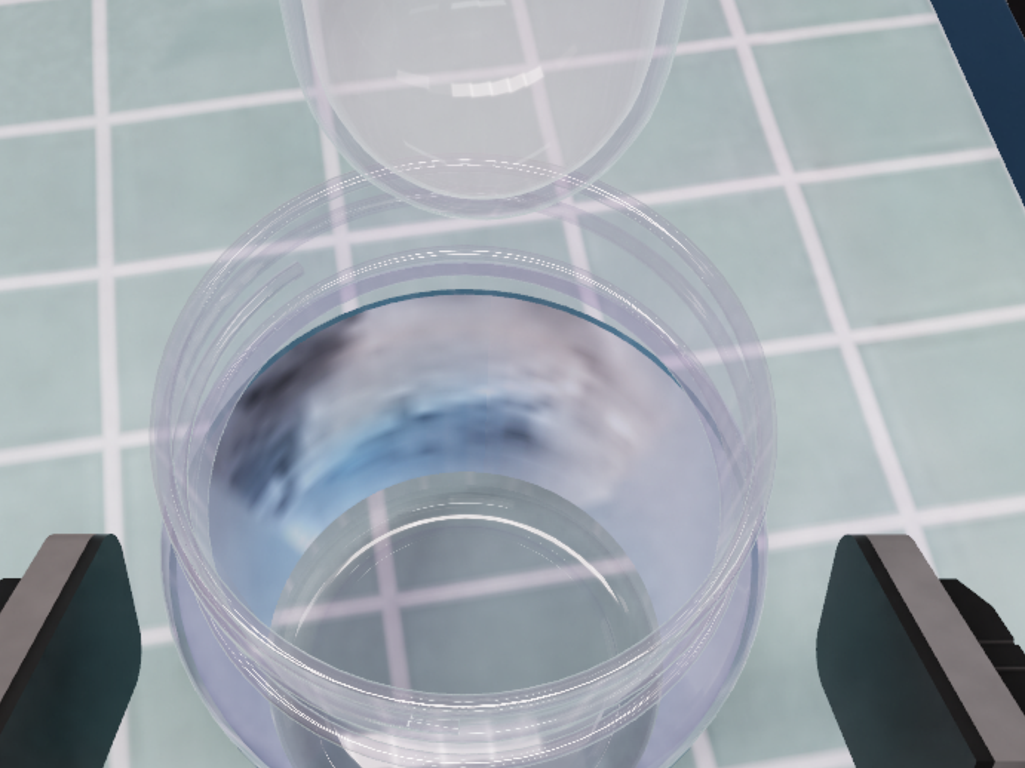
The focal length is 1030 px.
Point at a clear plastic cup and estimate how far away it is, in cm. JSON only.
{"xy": [502, 374], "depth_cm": 14.5}
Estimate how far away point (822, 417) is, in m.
0.20
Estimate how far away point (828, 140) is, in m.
0.22
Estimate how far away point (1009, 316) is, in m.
0.21
